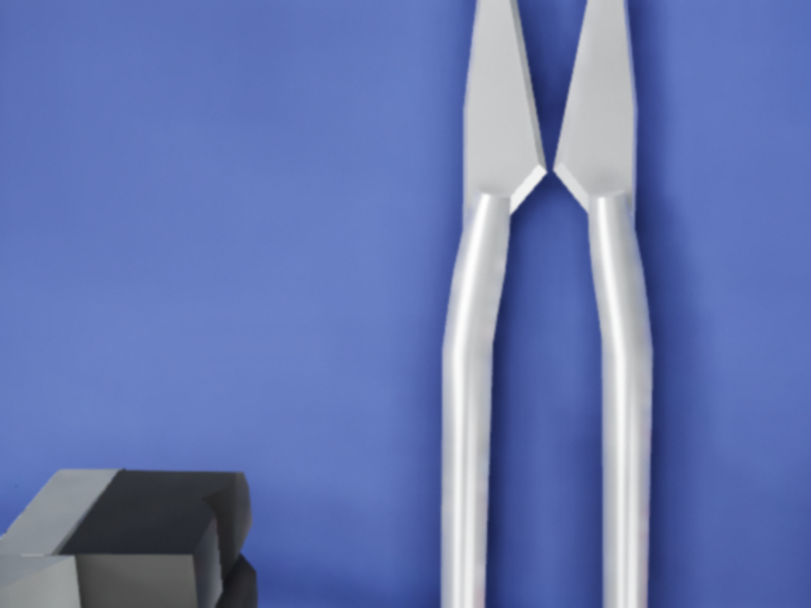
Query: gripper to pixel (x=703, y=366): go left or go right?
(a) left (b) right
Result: (b) right
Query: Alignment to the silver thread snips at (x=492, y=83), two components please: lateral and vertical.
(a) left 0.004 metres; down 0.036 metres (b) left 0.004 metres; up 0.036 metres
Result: (b) left 0.004 metres; up 0.036 metres
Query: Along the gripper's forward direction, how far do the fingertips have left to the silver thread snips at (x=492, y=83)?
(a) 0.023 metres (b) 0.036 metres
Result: (a) 0.023 metres
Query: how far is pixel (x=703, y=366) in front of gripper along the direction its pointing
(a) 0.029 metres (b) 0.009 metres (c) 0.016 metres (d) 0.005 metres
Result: (a) 0.029 metres
